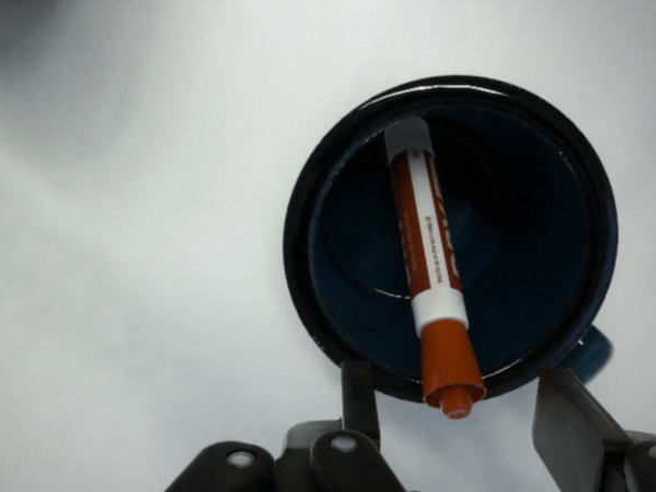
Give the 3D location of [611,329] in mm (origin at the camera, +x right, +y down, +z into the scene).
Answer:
(131, 39, 308)

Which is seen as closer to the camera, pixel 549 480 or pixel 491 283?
pixel 491 283

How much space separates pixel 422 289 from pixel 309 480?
4.21 inches

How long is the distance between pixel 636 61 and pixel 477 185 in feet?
0.29

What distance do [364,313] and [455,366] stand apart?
0.06 m

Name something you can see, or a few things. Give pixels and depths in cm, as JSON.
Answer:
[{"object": "marker", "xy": [431, 223], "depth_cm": 23.0}]

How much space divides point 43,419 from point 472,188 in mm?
224

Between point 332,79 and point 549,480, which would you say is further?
point 549,480

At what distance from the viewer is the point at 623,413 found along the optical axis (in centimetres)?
31.6

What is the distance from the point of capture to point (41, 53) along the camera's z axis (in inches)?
11.01

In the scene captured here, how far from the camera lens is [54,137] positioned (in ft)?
0.94

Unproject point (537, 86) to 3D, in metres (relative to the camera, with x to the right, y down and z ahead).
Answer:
(0.090, -0.068, 0.286)

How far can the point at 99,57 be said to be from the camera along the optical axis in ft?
0.92

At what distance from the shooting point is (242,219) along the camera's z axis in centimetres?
29.5

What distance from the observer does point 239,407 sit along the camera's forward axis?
0.31m

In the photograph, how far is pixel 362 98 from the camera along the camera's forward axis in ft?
0.94

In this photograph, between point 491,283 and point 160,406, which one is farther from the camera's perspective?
point 160,406

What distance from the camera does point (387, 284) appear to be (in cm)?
28.8
